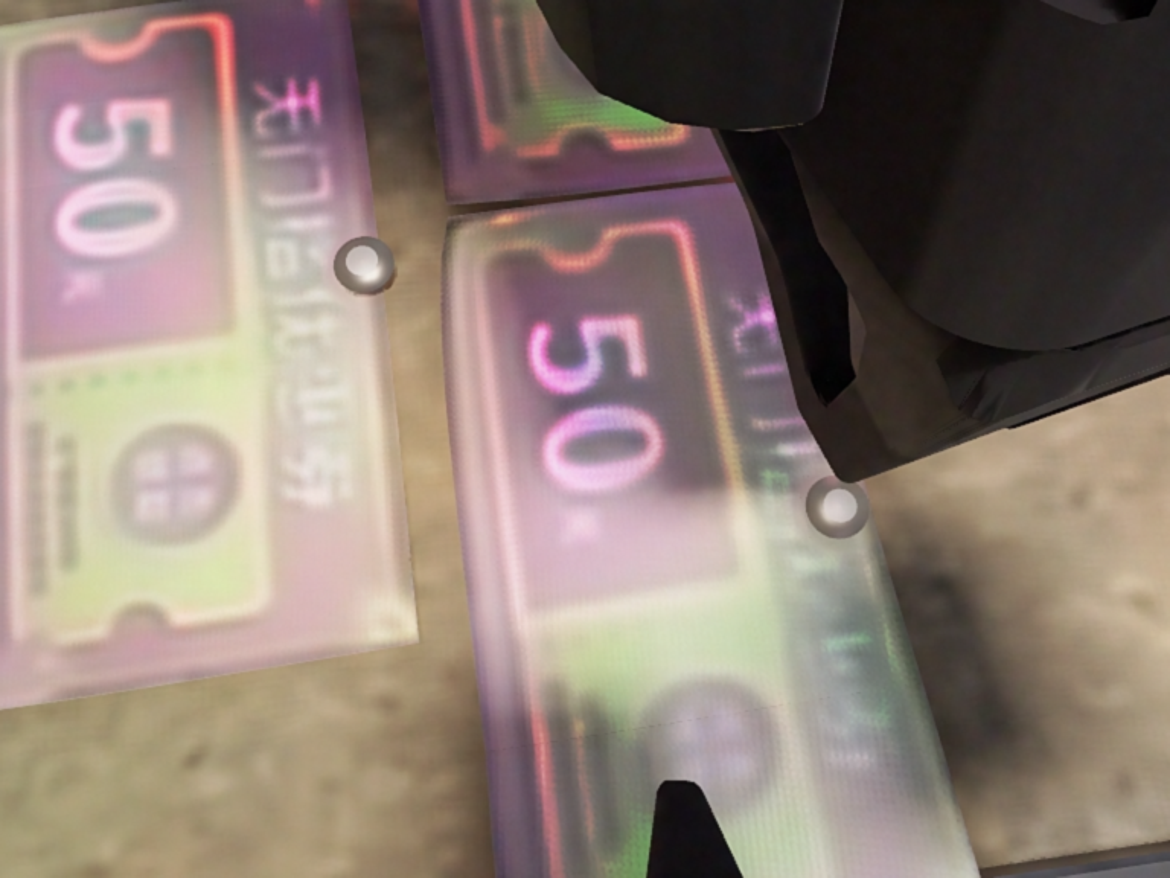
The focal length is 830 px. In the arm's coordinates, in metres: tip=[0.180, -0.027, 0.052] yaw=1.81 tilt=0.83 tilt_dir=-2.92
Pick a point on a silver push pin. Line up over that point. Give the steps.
Silver push pin: at (377, 259)
Going straight down, the gripper lands at: (657, 775)
Offset right in the picture ~ -0.048 m
Offset up in the picture ~ 0.086 m
Picture right, in the arm's axes = (cos(yaw), sin(yaw)) = (cos(1.81), sin(1.81)) = (-0.237, 0.972)
Picture up, in the arm's axes = (-sin(yaw), cos(yaw)) = (-0.972, -0.237)
Move = offset right * picture right + offset up * picture up = -0.048 * (-0.237, 0.972) + 0.086 * (-0.972, -0.237) = (-0.072, -0.067) m
New position = tip + move = (0.180, -0.027) + (-0.072, -0.067) = (0.108, -0.094) m
Distance to move = sqrt((-0.072)**2 + (-0.067)**2) = 0.098 m
Lined up before the move (within 0.02 m)? 0.098 >= 0.02, so no
